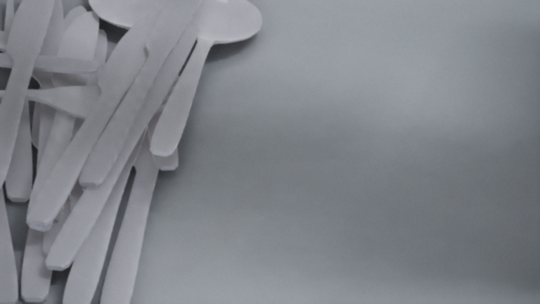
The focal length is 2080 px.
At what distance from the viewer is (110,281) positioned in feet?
2.28

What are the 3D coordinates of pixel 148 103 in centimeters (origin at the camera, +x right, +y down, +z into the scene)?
(-4.6, -1.8, 77.5)

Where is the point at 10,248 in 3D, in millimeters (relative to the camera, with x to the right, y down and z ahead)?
(-89, 33, 711)

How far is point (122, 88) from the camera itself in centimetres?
78.4

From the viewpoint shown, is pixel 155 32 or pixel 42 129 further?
pixel 155 32

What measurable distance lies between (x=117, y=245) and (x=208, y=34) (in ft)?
0.49

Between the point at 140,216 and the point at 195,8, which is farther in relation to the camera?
the point at 195,8

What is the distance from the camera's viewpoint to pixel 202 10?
0.86m

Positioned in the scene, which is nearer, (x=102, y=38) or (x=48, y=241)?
(x=48, y=241)

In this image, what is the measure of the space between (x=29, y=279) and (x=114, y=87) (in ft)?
0.37

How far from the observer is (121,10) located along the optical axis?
85.6 cm

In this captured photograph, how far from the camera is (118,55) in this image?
80.7cm

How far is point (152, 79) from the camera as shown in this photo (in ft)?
2.57

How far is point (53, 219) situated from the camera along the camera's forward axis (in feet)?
2.33

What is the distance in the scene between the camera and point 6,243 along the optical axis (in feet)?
2.34

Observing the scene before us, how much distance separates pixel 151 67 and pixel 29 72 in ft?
0.15

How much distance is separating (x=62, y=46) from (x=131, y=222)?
4.60 inches
